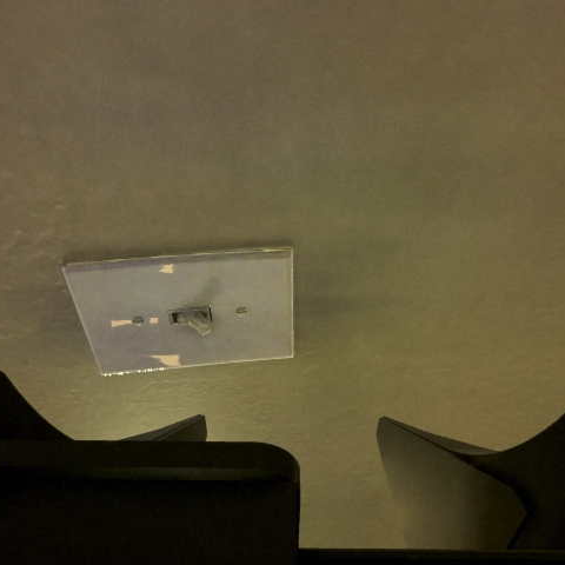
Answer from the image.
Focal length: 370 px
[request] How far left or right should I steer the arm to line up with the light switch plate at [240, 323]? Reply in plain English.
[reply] About 32 mm left.
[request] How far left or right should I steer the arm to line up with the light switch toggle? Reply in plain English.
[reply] About 52 mm left.
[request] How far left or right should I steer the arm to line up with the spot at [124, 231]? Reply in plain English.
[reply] About 87 mm left.
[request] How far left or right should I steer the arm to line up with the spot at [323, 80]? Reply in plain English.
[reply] About 14 mm right.
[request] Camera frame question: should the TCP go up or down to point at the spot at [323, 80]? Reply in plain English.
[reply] That's a move up.
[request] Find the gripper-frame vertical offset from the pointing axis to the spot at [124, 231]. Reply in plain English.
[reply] You'd move 55 mm up.
